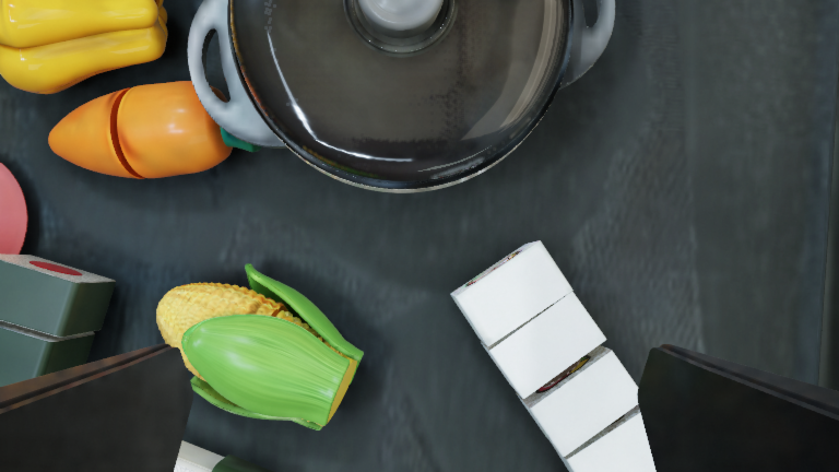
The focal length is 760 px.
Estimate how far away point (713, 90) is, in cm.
31.1
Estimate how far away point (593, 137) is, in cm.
31.0
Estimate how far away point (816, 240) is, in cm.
30.7
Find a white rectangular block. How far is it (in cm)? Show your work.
Pixel: (532, 353)
Edge pixels: (501, 371), (586, 310)
Span in the image = √((586 − 501)² + (371 − 310)²) = 105 px
True span ≈ 3.7 cm
Distance from the camera = focal length × true span / span in the image = 760 × 3.7 / 105 = 26.8 cm
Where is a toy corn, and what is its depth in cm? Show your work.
Pixel: (302, 373)
Edge pixels: (184, 333), (337, 392)
Span in the image = √((337 − 184)² + (392 − 333)²) = 164 px
True span ≈ 5.6 cm
Distance from the camera = focal length × true span / span in the image = 760 × 5.6 / 164 = 26.0 cm
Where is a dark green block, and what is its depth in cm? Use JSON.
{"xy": [28, 282], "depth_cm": 26.7}
